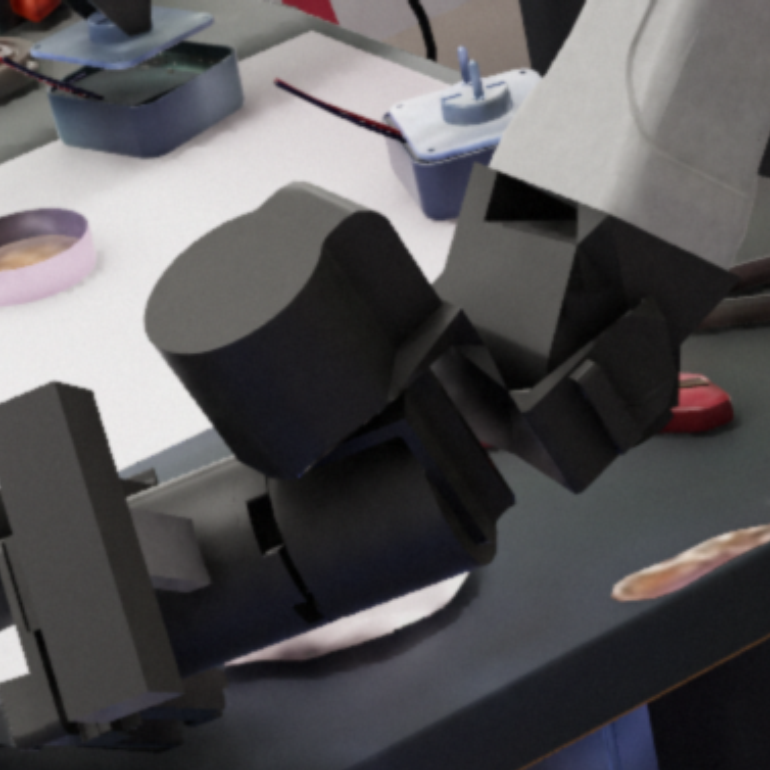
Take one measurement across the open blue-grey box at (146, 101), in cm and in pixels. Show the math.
Physical size ≈ 8.8 cm
Edges: (51, 109), (244, 93)
Size in pixels = √((244 − 51)² + (109 − 93)²) = 194 px
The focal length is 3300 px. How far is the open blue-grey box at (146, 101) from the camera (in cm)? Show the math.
Distance = focal length × physical size / size in pixels = 3300 × 8.8 / 194 = 149.7 cm
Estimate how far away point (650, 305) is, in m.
0.948
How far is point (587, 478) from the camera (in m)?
0.951
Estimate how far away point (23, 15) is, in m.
1.664
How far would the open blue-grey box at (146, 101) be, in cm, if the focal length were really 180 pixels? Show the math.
Distance = focal length × physical size / size in pixels = 180 × 8.8 / 194 = 8.2 cm
